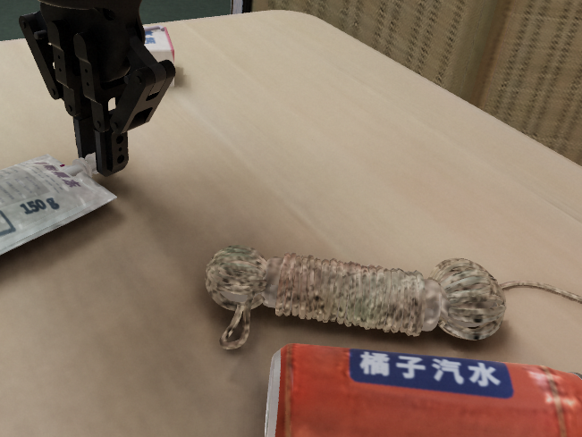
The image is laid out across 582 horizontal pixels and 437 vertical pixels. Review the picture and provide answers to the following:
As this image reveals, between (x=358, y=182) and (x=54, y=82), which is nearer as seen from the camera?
(x=54, y=82)

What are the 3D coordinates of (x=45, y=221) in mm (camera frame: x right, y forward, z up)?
(-153, 399, -2)

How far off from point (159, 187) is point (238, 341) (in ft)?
0.548

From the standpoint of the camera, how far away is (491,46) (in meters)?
1.231

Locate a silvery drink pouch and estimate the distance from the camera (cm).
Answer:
[31, 186], 40.8 cm

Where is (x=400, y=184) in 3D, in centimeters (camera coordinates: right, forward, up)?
(8.7, 51.3, 2.7)

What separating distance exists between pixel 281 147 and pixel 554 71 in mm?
879

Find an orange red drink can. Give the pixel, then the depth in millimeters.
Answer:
[450, 429], 277 millimeters

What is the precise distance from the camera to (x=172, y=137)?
1.756ft

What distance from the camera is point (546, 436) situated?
0.915ft

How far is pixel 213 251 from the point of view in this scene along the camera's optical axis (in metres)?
0.422

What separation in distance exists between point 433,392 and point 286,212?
0.211 metres

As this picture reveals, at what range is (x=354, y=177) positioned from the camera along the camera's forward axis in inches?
20.26

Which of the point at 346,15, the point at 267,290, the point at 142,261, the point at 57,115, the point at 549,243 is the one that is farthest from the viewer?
the point at 346,15

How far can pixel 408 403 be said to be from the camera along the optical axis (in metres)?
0.278

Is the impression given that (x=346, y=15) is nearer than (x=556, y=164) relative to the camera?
No

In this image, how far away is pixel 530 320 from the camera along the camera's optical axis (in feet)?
1.317

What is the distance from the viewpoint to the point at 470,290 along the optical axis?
14.21 inches

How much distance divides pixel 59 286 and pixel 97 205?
66 millimetres
